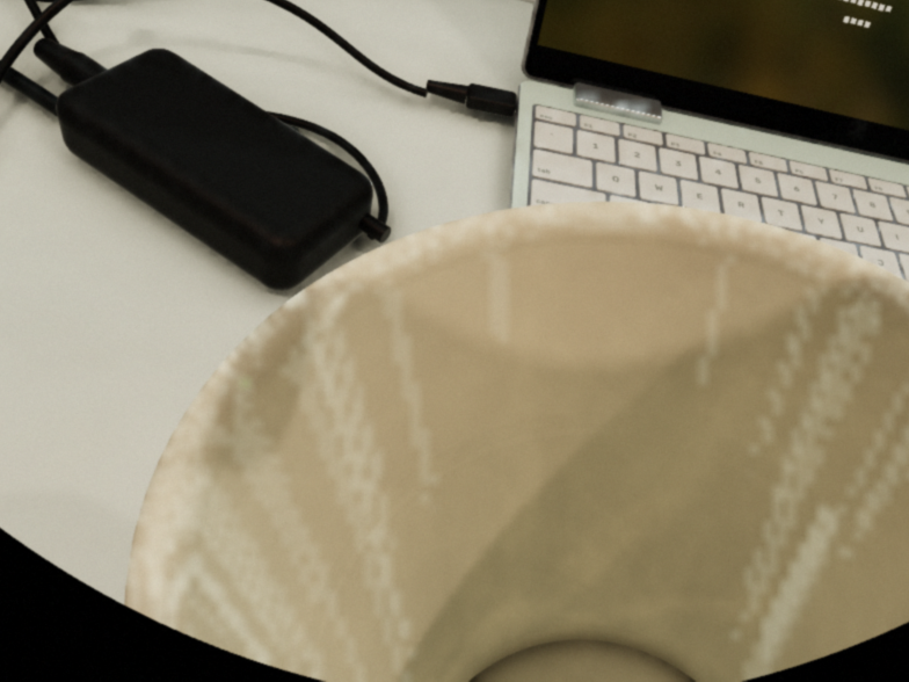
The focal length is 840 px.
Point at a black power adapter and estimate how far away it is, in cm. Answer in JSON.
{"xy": [188, 116], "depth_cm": 29.8}
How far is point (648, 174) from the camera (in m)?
0.363
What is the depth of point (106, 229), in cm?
29.2
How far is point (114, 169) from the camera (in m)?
0.294
